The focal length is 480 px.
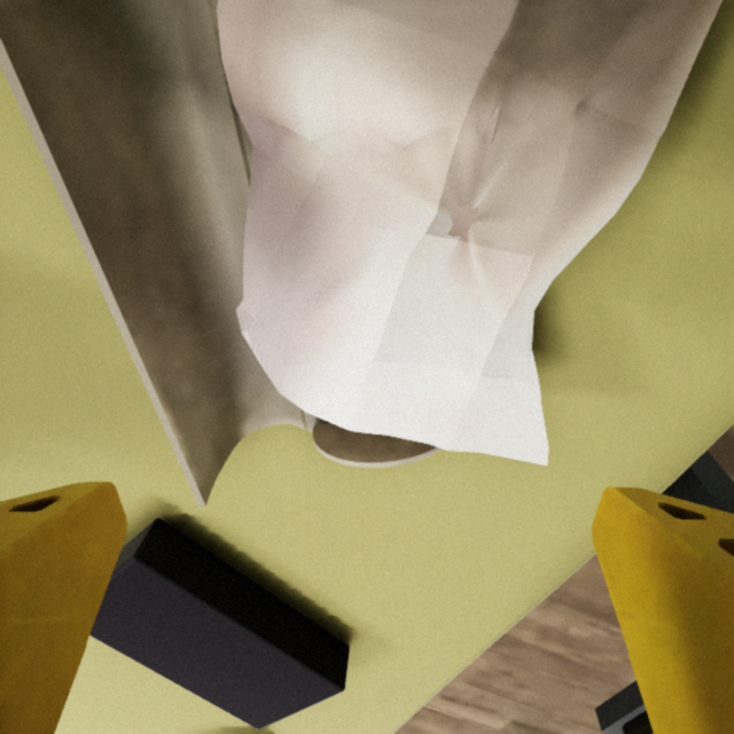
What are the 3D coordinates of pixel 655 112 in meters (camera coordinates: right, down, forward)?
(0.080, -0.070, 0.133)

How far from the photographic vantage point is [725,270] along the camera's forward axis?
0.538 ft

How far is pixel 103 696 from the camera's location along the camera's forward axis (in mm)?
347

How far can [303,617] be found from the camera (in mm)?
275

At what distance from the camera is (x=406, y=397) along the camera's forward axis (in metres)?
0.158

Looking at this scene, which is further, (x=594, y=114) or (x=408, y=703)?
(x=408, y=703)

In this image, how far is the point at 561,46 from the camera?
10.8 cm

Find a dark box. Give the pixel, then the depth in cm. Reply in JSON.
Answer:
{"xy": [260, 635], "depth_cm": 24.9}

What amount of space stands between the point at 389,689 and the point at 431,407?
0.246m

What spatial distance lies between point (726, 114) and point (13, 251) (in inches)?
9.71

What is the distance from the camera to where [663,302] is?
17.1 centimetres

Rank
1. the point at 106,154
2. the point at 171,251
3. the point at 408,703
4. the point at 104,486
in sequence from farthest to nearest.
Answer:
the point at 408,703
the point at 171,251
the point at 106,154
the point at 104,486

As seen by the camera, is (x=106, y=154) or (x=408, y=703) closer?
(x=106, y=154)

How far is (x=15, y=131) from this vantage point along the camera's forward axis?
162 mm

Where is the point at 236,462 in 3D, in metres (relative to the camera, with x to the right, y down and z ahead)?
(-0.061, 0.045, 0.226)

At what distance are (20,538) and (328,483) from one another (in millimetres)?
164

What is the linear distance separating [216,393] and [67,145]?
95 mm

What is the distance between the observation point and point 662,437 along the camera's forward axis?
0.653 ft
